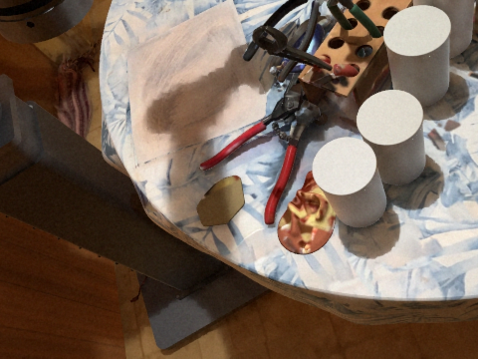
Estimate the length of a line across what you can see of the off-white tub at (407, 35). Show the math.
Actual size ~ 7.4 cm
Opposite edges: (388, 55), (449, 55)
Apparent size = 449 - 388 = 61 px
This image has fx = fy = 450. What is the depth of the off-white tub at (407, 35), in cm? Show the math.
Depth = focal length * actual size / apparent size = 450 * 7.4 / 61 = 54.6 cm
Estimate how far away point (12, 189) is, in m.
0.808
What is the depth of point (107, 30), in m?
0.948
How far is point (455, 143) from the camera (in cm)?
59.4
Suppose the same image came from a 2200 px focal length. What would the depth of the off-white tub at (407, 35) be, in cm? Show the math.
Depth = focal length * actual size / apparent size = 2200 * 7.4 / 61 = 266.9 cm
